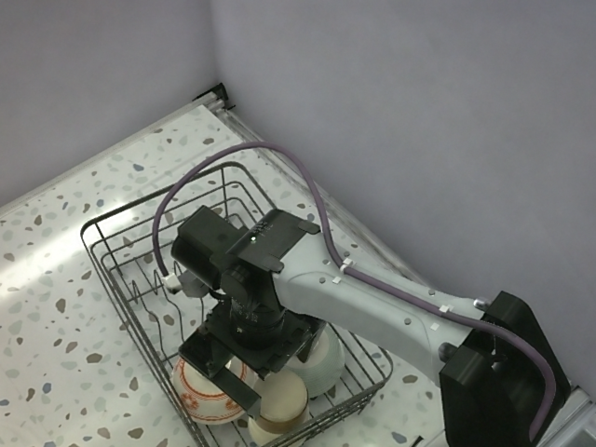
please estimate depth for the wire dish rack near (157, 359)
Measure in inches.
Answer:
41.6 inches
please estimate depth for the point at (528, 279)
Measure in inches.
Answer:
41.7 inches
please estimate depth for the point at (270, 319)
Measure in inches.
Answer:
32.1 inches
please estimate depth for the point at (25, 393)
Measure in inches.
Answer:
42.8 inches
please estimate depth for the point at (216, 249)
Measure in inches.
Answer:
31.3 inches
please estimate depth for the point at (535, 294)
Measure in inches.
Answer:
41.9 inches
Measure how far the wire dish rack near (157, 359) and the point at (216, 249) are from each other. Measure in inches.
Answer:
12.6 inches
depth of the point at (474, 277)
Measure in inches.
Answer:
45.4 inches
